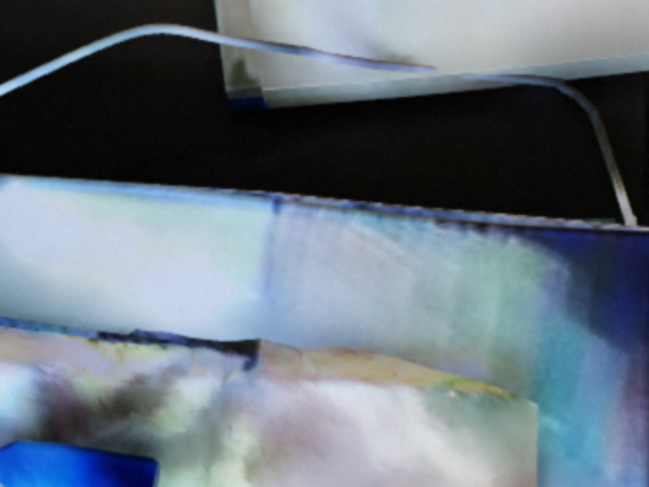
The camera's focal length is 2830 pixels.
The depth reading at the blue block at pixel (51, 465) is 41 inches.
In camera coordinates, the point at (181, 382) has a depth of 42 inches.
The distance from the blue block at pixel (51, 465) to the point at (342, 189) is 7 inches.
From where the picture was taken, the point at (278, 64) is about 45 inches away.
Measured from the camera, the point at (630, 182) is 45 inches away.
